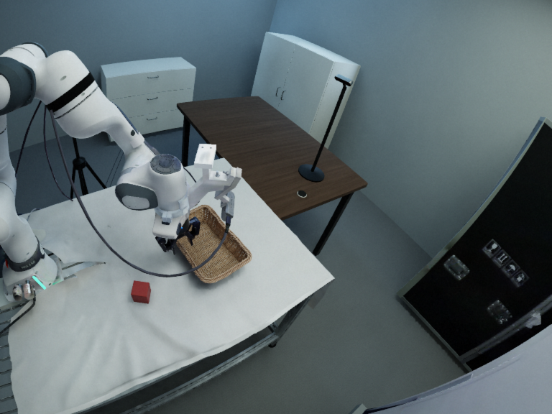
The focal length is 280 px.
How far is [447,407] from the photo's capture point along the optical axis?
55.3 cm

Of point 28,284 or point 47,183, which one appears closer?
point 28,284

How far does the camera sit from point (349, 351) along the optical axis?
1.529m

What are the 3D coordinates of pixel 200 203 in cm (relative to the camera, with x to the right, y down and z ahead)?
(-30.9, -1.3, 110.0)

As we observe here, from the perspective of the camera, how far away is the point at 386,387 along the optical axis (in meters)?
1.371

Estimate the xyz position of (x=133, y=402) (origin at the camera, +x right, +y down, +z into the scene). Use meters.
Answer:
(-0.718, 0.986, 1.018)

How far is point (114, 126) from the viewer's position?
532mm

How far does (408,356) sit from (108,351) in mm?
1788

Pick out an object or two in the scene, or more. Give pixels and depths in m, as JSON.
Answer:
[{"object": "red cube", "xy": [138, 292], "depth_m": 0.711}]

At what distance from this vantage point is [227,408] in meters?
1.139

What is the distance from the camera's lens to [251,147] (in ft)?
5.072

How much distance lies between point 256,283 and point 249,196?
43.1 centimetres

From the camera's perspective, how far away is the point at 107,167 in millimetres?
2165

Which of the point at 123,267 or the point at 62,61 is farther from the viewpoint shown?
the point at 123,267

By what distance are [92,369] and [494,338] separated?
210.1cm

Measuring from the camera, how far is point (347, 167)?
1.656 m

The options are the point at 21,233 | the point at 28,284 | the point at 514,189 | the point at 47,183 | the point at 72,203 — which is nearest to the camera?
the point at 21,233

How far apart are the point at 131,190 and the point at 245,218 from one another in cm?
58.3
